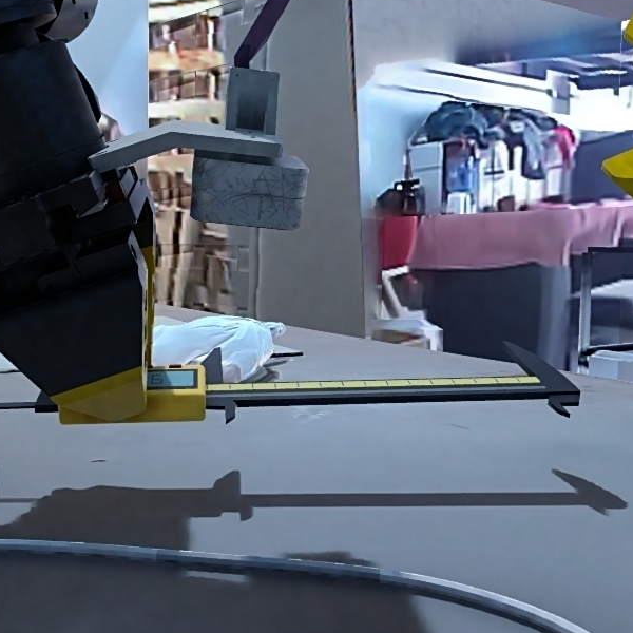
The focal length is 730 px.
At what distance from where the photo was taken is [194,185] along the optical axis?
0.256m

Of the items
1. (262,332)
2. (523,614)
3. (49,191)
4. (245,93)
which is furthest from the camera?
(262,332)

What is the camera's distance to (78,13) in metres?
0.314

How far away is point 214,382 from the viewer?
32.2 centimetres

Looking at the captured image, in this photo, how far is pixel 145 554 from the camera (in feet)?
0.770

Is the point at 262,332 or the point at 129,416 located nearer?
the point at 129,416

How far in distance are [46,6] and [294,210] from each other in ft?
0.372

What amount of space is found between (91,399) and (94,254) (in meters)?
0.055

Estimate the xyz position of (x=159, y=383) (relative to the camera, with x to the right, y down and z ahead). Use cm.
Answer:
(-6.7, 2.8, 30.4)

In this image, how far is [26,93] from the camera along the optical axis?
0.239 meters

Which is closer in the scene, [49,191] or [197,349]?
[49,191]

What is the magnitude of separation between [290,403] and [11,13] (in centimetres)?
18.4

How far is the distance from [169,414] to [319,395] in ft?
0.211

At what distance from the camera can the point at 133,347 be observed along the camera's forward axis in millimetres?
257

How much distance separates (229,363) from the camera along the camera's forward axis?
530 millimetres

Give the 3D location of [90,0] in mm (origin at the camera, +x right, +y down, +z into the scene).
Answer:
(-105, -146, 325)

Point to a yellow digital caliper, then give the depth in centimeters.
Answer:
(200, 390), 30.0 centimeters

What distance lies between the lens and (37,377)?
255mm
